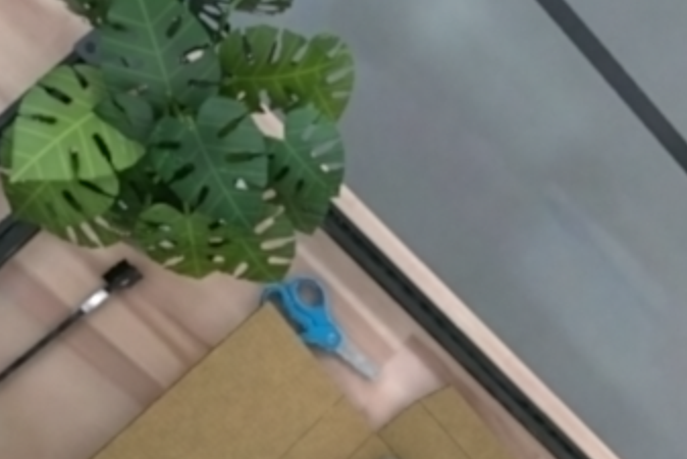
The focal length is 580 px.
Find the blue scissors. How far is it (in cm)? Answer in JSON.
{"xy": [329, 333], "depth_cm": 48.4}
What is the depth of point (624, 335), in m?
1.55
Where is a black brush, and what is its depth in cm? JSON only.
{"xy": [131, 276], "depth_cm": 45.1}
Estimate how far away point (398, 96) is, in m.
1.42
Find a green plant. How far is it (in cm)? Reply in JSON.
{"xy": [196, 174], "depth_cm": 26.9}
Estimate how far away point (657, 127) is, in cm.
160.9
